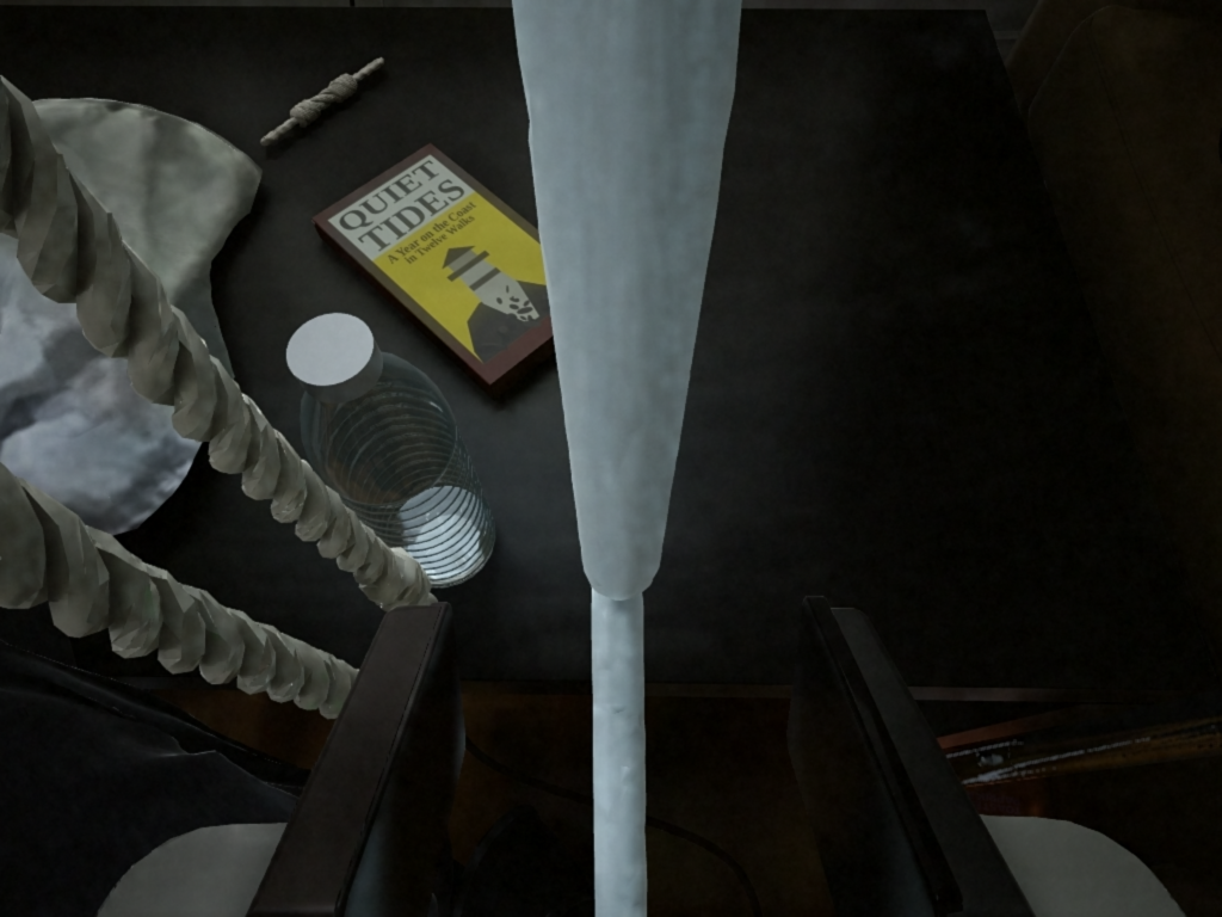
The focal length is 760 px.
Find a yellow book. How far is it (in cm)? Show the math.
Pixel: (454, 246)
Edge pixels: (404, 316), (508, 205)
Apparent size = √((508 − 404)² + (316 − 205)²) = 152 px
Real size ≈ 10.8 cm
Distance = focal length × real size ÷ apparent size = 760 × 10.8 ÷ 152 = 54.0 cm
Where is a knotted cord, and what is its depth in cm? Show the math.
Pixel: (297, 112)
Edge pixels: (260, 143), (384, 60)
Apparent size = √((384 − 260)² + (143 − 60)²) = 149 px
Real size ≈ 12.1 cm
Distance = focal length × real size ÷ apparent size = 760 × 12.1 ÷ 149 = 61.7 cm
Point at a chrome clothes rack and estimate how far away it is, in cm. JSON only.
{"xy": [1197, 730], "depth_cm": 30.2}
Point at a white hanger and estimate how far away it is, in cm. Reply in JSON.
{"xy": [652, 152], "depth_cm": 2.3}
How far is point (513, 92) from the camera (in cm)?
60.5
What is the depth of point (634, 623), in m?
0.098
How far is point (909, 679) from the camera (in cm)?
40.5
